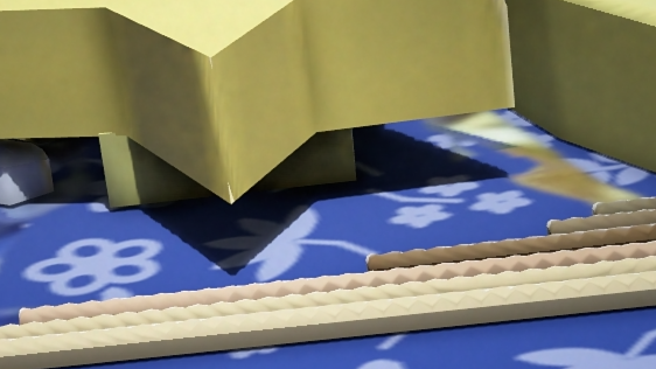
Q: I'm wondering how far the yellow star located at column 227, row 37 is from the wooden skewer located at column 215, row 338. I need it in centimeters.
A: 4.1
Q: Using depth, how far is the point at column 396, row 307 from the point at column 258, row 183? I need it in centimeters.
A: 5.4
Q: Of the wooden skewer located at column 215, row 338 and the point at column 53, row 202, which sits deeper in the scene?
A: point at column 53, row 202
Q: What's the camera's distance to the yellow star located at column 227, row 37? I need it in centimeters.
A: 28.6
